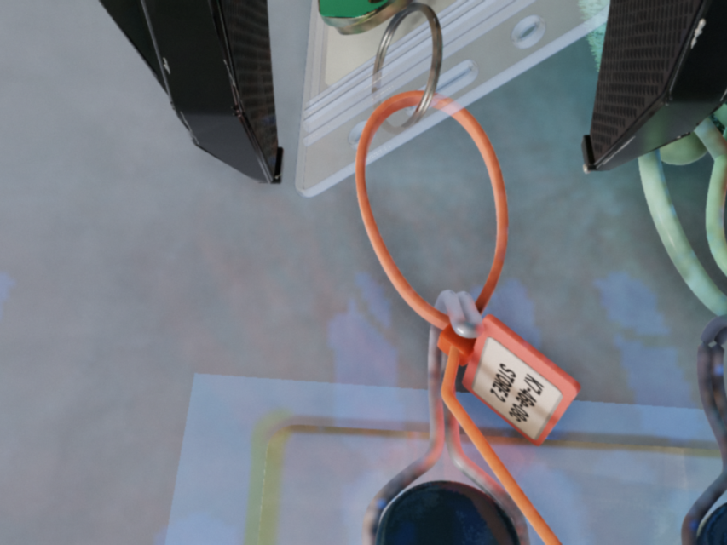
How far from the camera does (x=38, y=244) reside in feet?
0.459

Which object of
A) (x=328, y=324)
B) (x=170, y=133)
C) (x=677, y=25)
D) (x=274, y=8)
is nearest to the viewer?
(x=677, y=25)

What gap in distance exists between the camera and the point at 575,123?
176 millimetres

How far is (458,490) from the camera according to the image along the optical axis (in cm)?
11.0

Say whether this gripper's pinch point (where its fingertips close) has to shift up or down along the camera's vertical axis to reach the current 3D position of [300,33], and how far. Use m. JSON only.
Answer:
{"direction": "up", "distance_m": 0.037}

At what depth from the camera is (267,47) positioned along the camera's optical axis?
11.0 cm

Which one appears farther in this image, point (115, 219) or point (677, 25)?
point (115, 219)

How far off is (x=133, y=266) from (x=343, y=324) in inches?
1.42

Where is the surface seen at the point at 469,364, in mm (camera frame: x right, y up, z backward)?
(15, -13, -121)

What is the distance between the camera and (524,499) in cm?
10.4

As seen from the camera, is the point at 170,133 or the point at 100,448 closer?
the point at 100,448

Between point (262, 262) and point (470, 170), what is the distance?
0.047 m

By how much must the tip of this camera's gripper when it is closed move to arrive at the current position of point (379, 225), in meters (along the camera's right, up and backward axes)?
(-0.007, -0.007, -0.029)

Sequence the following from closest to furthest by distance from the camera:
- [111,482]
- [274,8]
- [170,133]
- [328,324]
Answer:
[111,482]
[328,324]
[170,133]
[274,8]

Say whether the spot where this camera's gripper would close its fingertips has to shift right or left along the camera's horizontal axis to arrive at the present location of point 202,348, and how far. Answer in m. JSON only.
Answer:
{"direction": "left", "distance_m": 0.035}

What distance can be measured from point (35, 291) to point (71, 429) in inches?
1.03

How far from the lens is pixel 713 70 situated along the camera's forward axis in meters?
0.087

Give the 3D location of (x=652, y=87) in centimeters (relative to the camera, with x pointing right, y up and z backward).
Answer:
(3.3, 2.1, -9.4)

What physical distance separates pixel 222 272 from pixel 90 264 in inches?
0.84

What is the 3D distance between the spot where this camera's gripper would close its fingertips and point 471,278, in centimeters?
3.0

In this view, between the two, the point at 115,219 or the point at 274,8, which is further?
the point at 274,8

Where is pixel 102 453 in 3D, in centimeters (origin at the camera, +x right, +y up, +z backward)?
(-3.7, -2.5, -11.8)

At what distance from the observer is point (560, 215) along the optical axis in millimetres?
158

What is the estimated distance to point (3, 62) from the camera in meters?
0.167

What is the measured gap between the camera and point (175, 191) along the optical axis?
151 millimetres

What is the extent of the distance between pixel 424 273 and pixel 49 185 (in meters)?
0.068

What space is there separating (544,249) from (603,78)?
45mm
